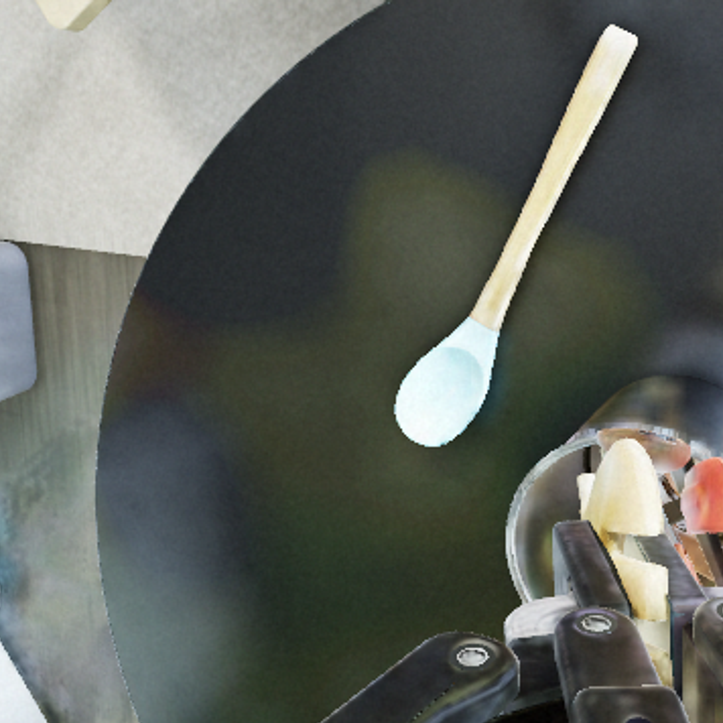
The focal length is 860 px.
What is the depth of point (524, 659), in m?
0.124
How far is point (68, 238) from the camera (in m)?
1.705
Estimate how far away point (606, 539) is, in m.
0.158
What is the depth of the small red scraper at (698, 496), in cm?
43.0
